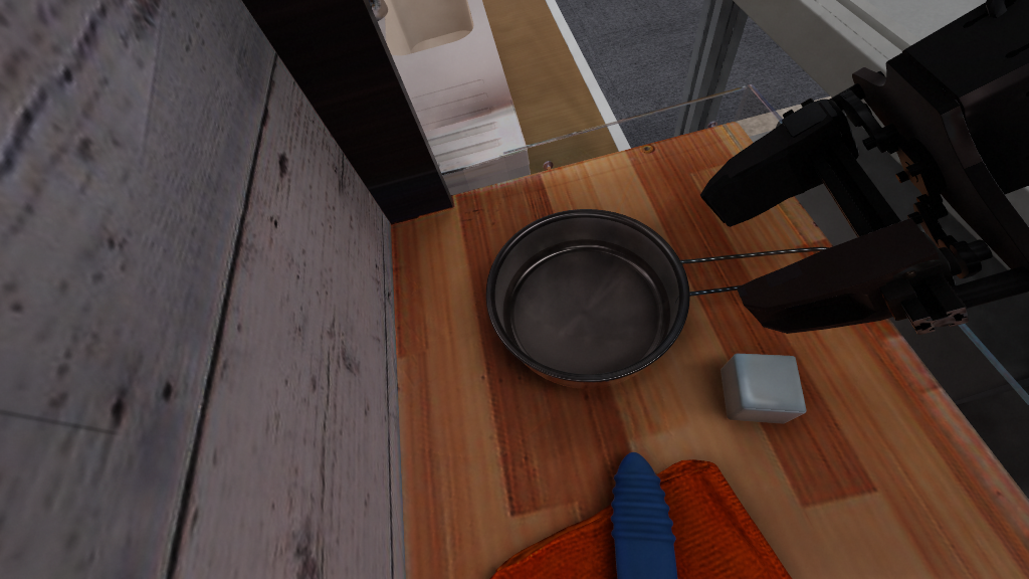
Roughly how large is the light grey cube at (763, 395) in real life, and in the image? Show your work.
Real size ≈ 3.0 cm
Edge pixels: (763, 355), (763, 421)
Apparent size = 421 - 355 = 66 px
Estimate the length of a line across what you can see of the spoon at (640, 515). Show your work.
Real size ≈ 2.2 cm
Edge pixels: (611, 517), (668, 514)
Apparent size = √((668 - 611)² + (517 - 514)²) = 57 px
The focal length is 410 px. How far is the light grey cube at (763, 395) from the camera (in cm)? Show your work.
Depth = focal length × real size / apparent size = 410 × 3.0 / 66 = 18.6 cm
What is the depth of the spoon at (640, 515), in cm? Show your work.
Depth = focal length × real size / apparent size = 410 × 2.2 / 57 = 15.8 cm
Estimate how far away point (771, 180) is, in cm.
16.0
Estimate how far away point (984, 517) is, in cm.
15.8
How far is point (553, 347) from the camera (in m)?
0.219
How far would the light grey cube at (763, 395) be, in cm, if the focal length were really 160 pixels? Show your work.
Depth = focal length × real size / apparent size = 160 × 3.0 / 66 = 7.3 cm
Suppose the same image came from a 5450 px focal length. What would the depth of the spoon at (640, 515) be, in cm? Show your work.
Depth = focal length × real size / apparent size = 5450 × 2.2 / 57 = 210.4 cm
